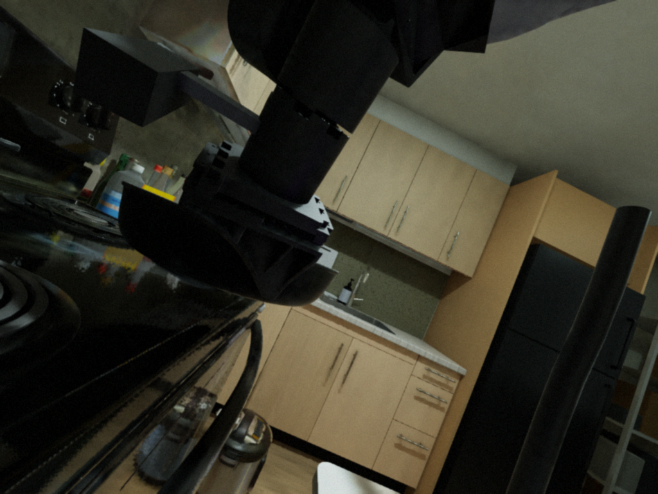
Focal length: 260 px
Q1. Could you estimate how far the surface at (46, 482) is from the camera (mm)? Number only.
A1. 112

Q2. Could you check if the surface at (255, 82) is closer to the camera than 700 millimetres?
A2. no

Q3. Could you estimate how far the kitchen cabinet at pixel (356, 420) is from the camera (mm)? Number only.
A3. 1502

Q4. distance camera the surface at (253, 126)
Measure in mm. Number only.
A4. 157

Q5. Quick one: the surface at (69, 386) or the surface at (30, 459), which is farther out from the camera?
A5. surface at (69, 386)

Q6. which is nearer, the surface at (160, 93) or the surface at (31, 215)
A6. surface at (160, 93)

